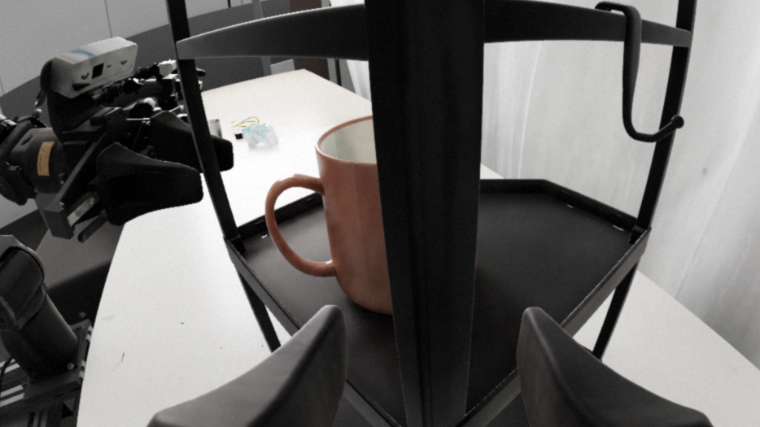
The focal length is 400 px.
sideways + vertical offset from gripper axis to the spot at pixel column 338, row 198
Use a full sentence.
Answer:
The sideways and vertical offset from the gripper's axis to the spot at pixel column 338, row 198 is 43 millimeters left and 21 millimeters up.
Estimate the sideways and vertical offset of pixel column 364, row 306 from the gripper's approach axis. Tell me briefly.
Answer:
Move the gripper 36 millimeters left and 41 millimeters down.
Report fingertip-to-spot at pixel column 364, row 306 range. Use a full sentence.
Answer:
The spot at pixel column 364, row 306 sits 96 millimeters from the gripper's fingertips.
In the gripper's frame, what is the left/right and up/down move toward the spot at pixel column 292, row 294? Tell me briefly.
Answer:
The gripper should go 85 millimeters left and 47 millimeters down.
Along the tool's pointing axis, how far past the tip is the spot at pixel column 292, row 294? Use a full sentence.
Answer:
Moving straight along its axis, the tool tip reaches the level of the spot at pixel column 292, row 294 after 100 millimeters.
